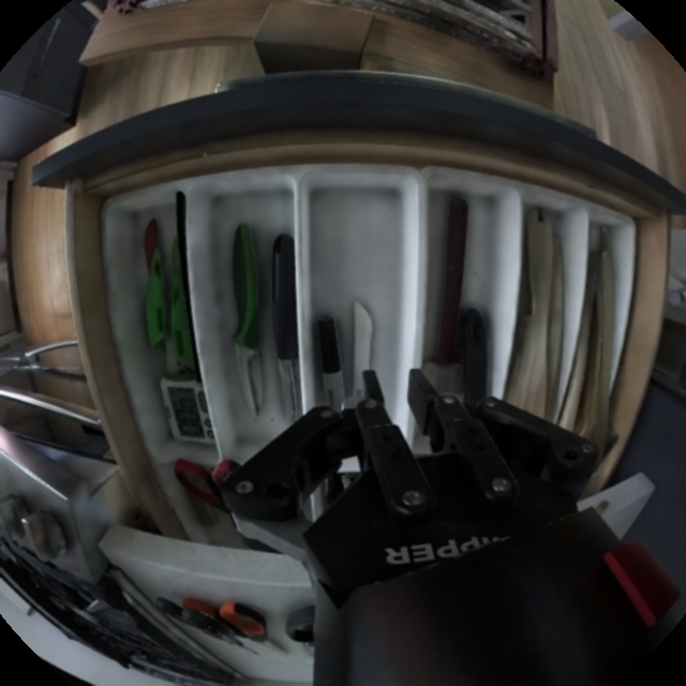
To get the tool pointing straight at the wooden spatula at column 530, row 399, which way do I go and by how much, in centimetres? Leave out the unit. Count right and up as positive.
17.3, -6.4
distance left right from fingers to the maroon handled spatula at column 441, row 378, in centimetres? Leave out the unit. Positive means right.
7.5
sideways offset the paring knife at column 361, row 351 vs gripper
(in centimetres) Leave out the unit. Count right as positive.
-0.6
